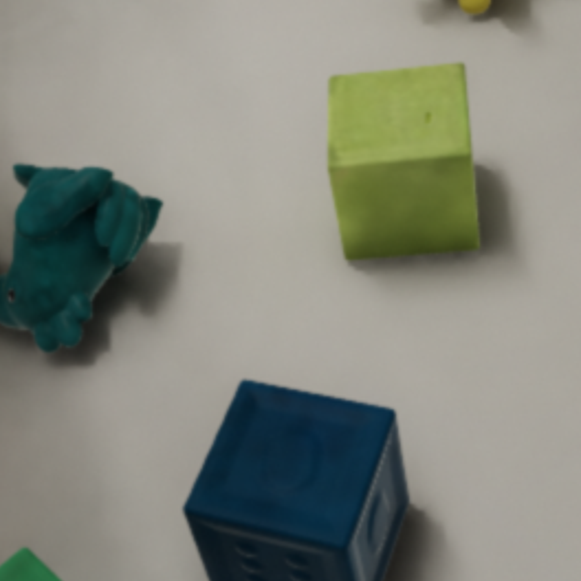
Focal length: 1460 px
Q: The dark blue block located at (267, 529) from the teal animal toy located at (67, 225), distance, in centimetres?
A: 17
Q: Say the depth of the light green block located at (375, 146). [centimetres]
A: 55
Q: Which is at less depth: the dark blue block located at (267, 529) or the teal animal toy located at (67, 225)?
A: dark blue block
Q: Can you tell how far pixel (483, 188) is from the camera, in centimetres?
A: 61
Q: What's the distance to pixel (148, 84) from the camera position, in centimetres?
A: 69
